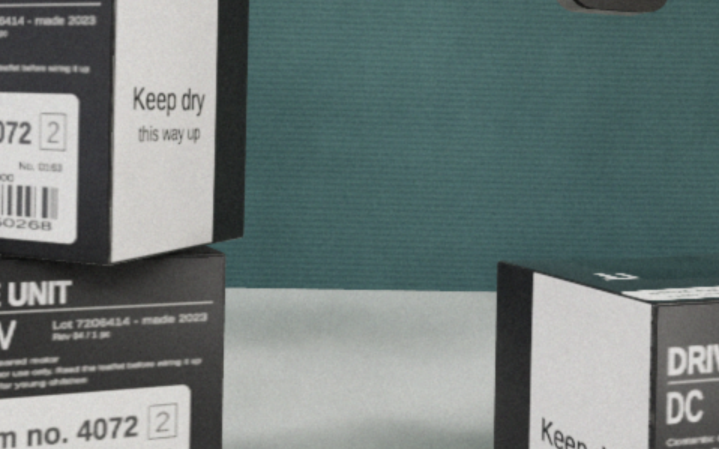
Along the camera's viewing axis, the spot at pixel (559, 311) is 19 centimetres out.
As the crow flies, the spot at pixel (41, 218) to the spot at pixel (610, 350) is 9 centimetres.
In camera coordinates, the spot at pixel (458, 304) has a depth of 48 centimetres.
Between the spot at pixel (458, 304) and the spot at pixel (395, 347), the distance is 9 centimetres.
